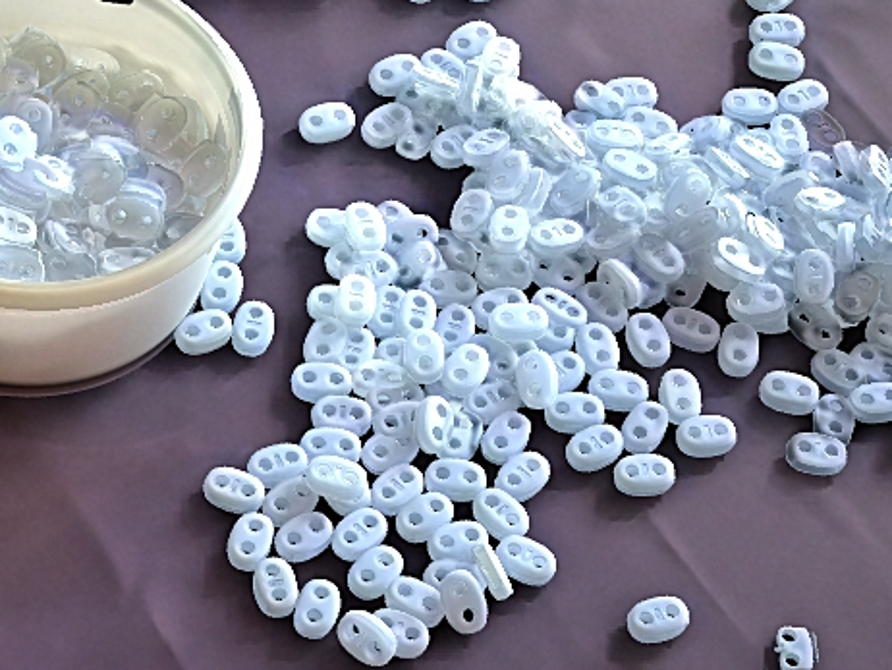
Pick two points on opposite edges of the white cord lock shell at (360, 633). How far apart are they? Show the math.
Actual span ≈ 2.3 cm
Edge pixels: (342, 618), (391, 658)
Span in pixels = √((391 − 342)² + (658 − 618)²) = 63 px
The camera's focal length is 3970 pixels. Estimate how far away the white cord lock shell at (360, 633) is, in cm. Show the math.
Depth = focal length × actual span ÷ span in pixels = 3970 × 2.3 ÷ 63 = 144.9 cm
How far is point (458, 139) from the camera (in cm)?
156.5
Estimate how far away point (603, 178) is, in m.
1.55
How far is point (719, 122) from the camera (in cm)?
156.7
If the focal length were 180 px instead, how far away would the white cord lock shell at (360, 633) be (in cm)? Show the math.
Depth = focal length × actual span ÷ span in pixels = 180 × 2.3 ÷ 63 = 6.6 cm
